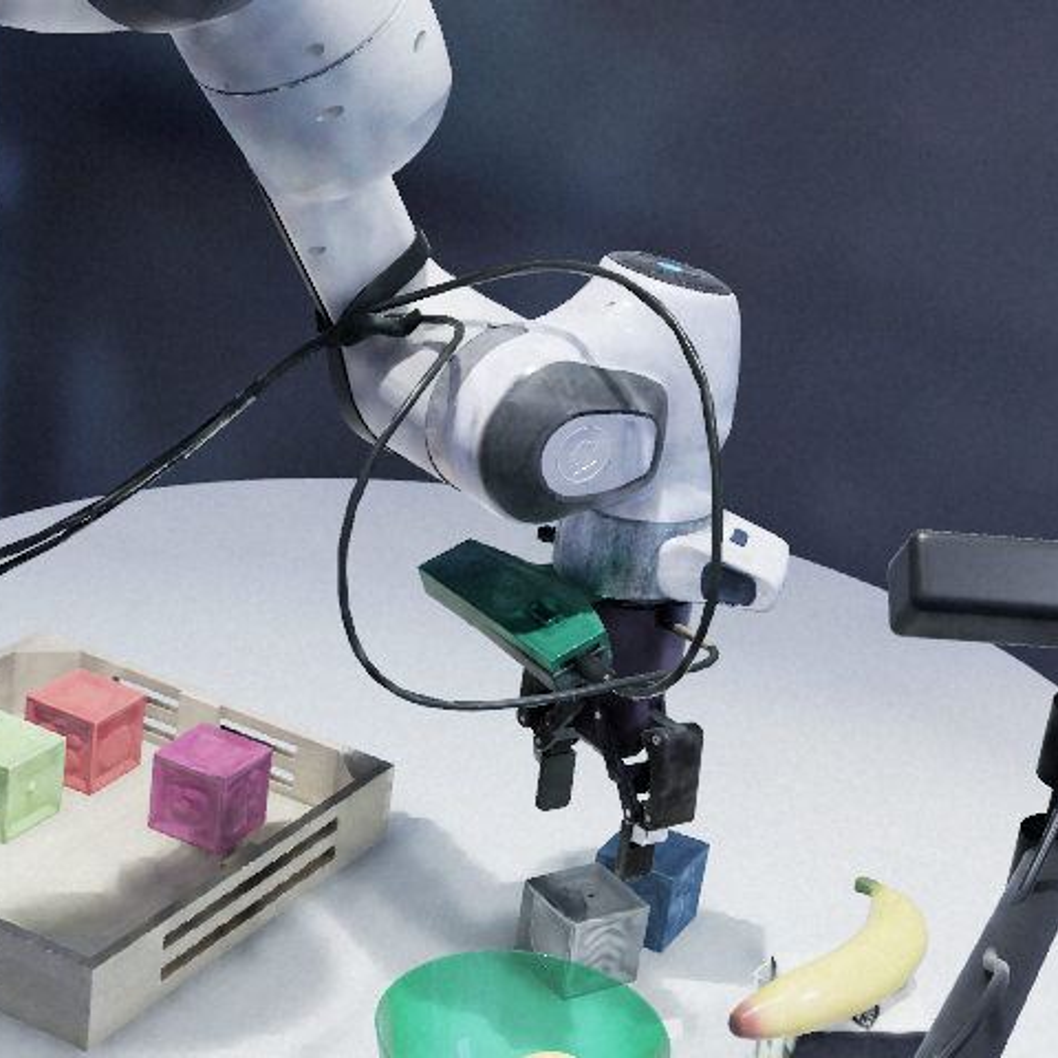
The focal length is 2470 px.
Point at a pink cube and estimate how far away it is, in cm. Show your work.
Position in the image: (214, 781)
Edges: (152, 765), (266, 810)
Apparent size = √((266 − 152)² + (810 − 765)²) = 123 px
True size ≈ 8.0 cm
Distance = focal length × true size / apparent size = 2470 × 8.0 / 123 = 160.7 cm
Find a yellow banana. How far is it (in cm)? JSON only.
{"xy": [865, 986], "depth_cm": 133.7}
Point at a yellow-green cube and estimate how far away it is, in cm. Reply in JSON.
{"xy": [5, 787], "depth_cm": 148.3}
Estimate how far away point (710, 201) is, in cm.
223.8
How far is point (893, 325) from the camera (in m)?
2.203
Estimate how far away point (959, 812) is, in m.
1.747
